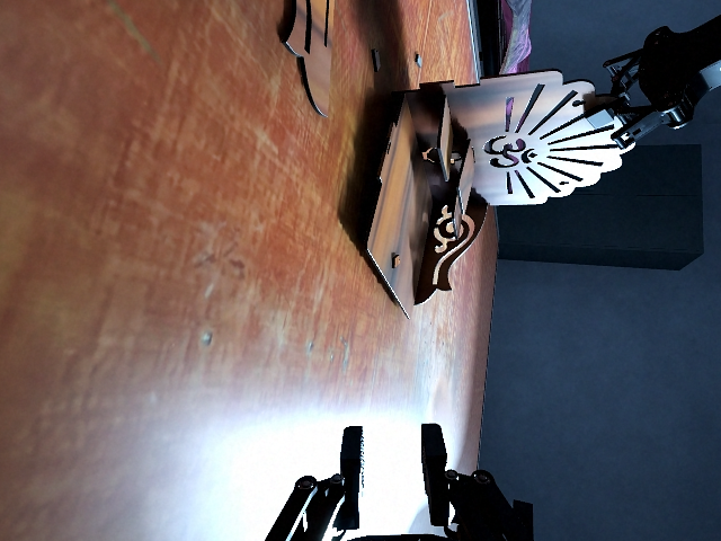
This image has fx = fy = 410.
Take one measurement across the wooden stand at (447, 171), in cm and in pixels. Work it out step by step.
True size ≈ 22.3 cm
Endpoints: (366, 232), (572, 80)
Apparent size = √((572 − 366)² + (232 − 80)²) = 256 px
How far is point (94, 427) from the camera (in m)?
0.141
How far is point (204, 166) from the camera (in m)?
0.179
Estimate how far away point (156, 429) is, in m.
0.165
